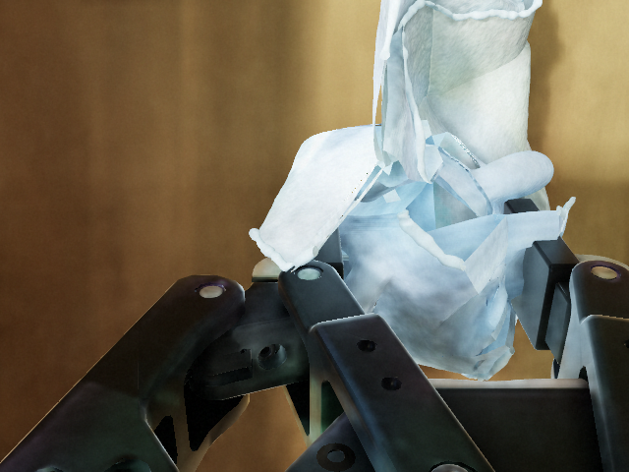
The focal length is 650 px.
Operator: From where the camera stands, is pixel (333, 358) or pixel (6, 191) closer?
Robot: Pixel (333, 358).
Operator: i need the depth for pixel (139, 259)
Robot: Roughly 20.5 cm.
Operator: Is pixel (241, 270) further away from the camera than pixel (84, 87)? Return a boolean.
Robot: True
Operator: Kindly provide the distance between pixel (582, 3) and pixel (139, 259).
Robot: Roughly 17.3 cm.
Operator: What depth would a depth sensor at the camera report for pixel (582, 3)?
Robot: Roughly 22.6 cm.
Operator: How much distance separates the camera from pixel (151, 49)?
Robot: Roughly 19.0 cm.
